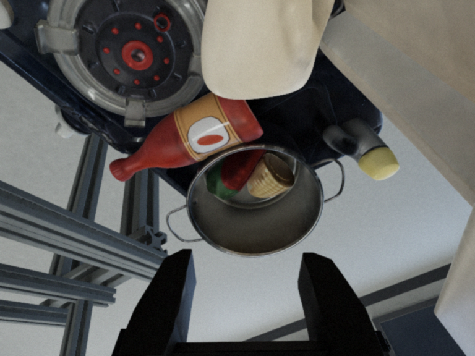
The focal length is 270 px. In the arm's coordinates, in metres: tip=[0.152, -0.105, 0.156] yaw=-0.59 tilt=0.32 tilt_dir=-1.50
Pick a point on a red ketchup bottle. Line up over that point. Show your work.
Red ketchup bottle: at (185, 125)
Going straight down, the gripper lands at: (218, 147)
Offset right in the image ≈ -0.021 m
Offset up in the image ≈ 0.031 m
Image right, in the arm's axes = (cos(yaw), sin(yaw)) = (cos(-0.59), sin(-0.59)) = (0.831, -0.556)
Image up, in the arm's axes = (-sin(yaw), cos(yaw)) = (0.556, 0.831)
Move = offset right × image right + offset up × image up = -0.021 × (0.831, -0.556) + 0.031 × (0.556, 0.831) = (0.000, 0.037) m
New position = tip + move = (0.152, -0.105) + (0.000, 0.037) = (0.152, -0.068) m
Distance to move = √(0.000² + 0.037²) = 0.037 m
Lined up before moving (within 0.02 m)? 0.037 ≥ 0.02, so no
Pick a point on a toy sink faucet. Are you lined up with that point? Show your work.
Toy sink faucet: at (360, 137)
Going straight down, the gripper lands at: (218, 147)
Offset right in the image ≈ 0.105 m
Offset up in the image ≈ -0.002 m
Image right, in the arm's axes = (cos(yaw), sin(yaw)) = (cos(-0.59), sin(-0.59)) = (0.831, -0.556)
Image up, in the arm's axes = (-sin(yaw), cos(yaw)) = (0.556, 0.831)
Move = offset right × image right + offset up × image up = 0.105 × (0.831, -0.556) + (-0.002) × (0.556, 0.831) = (0.086, -0.060) m
New position = tip + move = (0.152, -0.105) + (0.086, -0.060) = (0.238, -0.165) m
Distance to move = √(0.086² + (-0.060)²) = 0.105 m
Lined up (within 0.02 m)? 0.105 ≥ 0.02, so no
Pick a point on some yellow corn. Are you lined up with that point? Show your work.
Yellow corn: at (279, 174)
Going straight down, the gripper lands at: (218, 147)
Offset right in the image ≈ 0.046 m
Offset up in the image ≈ -0.031 m
Image right, in the arm's axes = (cos(yaw), sin(yaw)) = (cos(-0.59), sin(-0.59)) = (0.831, -0.556)
Image up, in the arm's axes = (-sin(yaw), cos(yaw)) = (0.556, 0.831)
Move = offset right × image right + offset up × image up = 0.046 × (0.831, -0.556) + (-0.031) × (0.556, 0.831) = (0.021, -0.051) m
New position = tip + move = (0.152, -0.105) + (0.021, -0.051) = (0.173, -0.156) m
Distance to move = √(0.021² + (-0.051)²) = 0.055 m
Lined up (within 0.02 m)? 0.055 ≥ 0.02, so no
